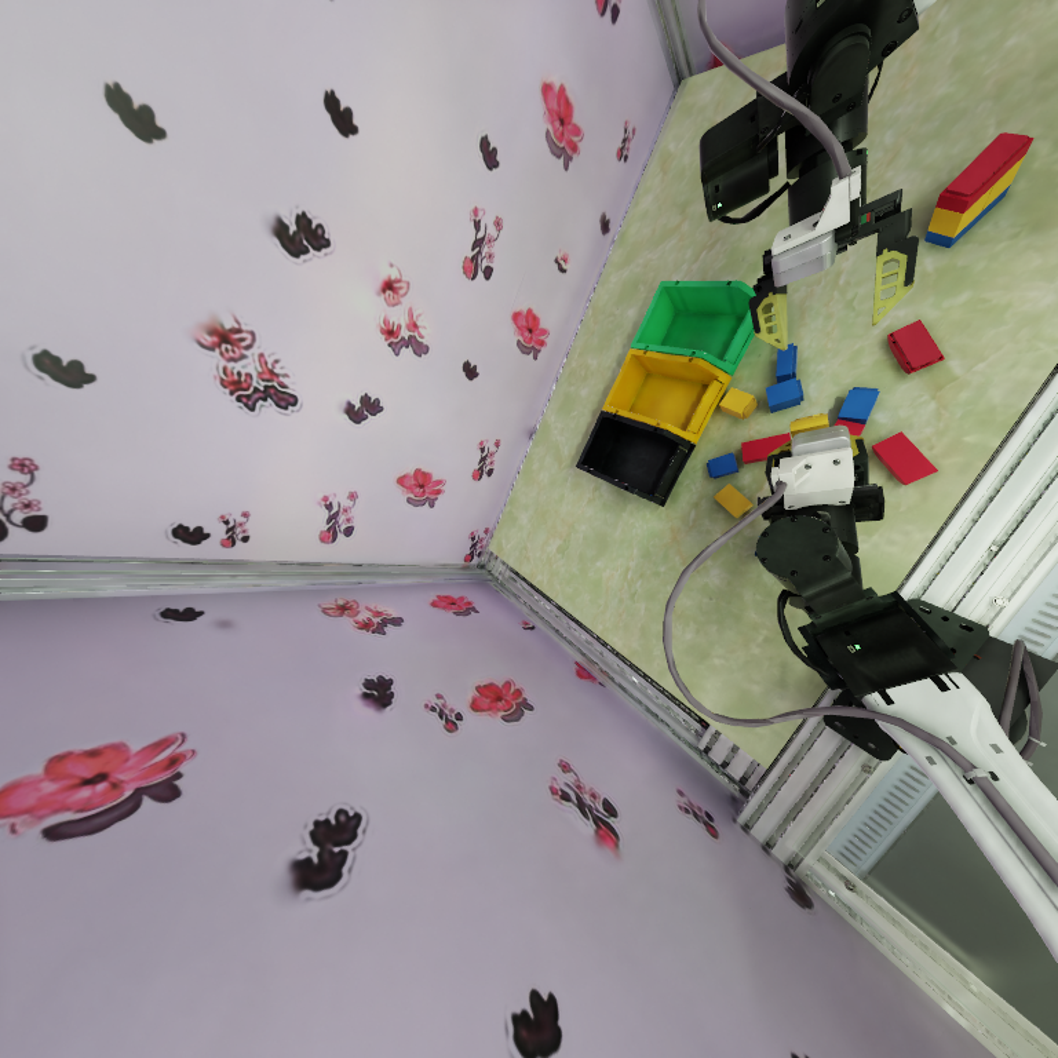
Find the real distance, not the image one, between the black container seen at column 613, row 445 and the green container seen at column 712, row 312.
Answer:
28.6 cm.
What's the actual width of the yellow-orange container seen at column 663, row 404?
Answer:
12.1 cm.
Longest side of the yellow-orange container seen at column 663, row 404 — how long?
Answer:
18.1 cm.
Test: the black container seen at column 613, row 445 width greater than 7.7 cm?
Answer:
Yep.
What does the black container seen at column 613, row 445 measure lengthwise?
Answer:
18.5 cm.
